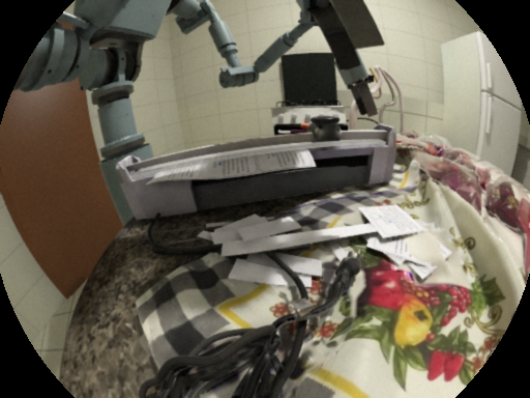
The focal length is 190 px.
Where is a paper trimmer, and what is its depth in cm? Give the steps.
Location: (359, 147)
Edge pixels: (254, 138), (263, 200)
Size in the image = √((263 - 254)² + (200 - 138)²) = 63 px
Physical size ≈ 7.7 cm
Distance = focal length × physical size / size in the image = 190 × 7.7 / 63 = 23.2 cm
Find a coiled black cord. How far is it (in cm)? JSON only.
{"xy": [210, 358], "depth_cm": 5.5}
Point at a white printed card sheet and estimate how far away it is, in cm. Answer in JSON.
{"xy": [280, 160], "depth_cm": 19.5}
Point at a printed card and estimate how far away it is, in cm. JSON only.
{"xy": [393, 215], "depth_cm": 17.1}
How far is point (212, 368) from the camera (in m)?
0.074
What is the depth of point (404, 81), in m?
1.225
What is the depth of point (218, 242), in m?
0.169
